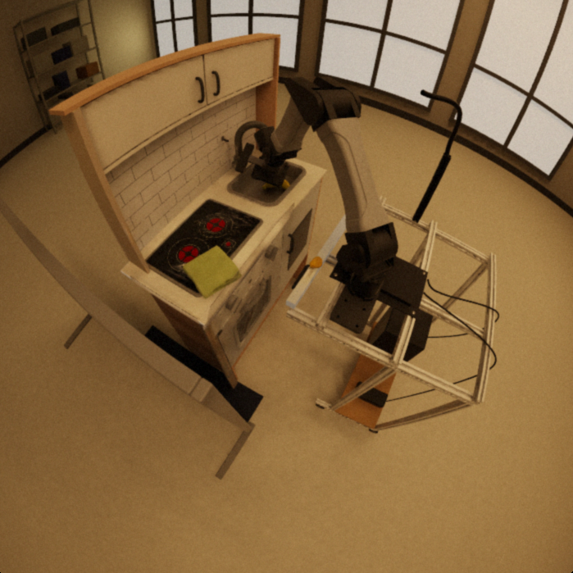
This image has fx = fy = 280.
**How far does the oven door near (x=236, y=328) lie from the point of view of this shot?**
Approximately 79.8cm.

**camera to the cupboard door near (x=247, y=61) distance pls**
Approximately 54.9cm.

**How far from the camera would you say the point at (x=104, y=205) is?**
Approximately 45.5cm.

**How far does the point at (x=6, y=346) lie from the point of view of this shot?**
Approximately 107.7cm.

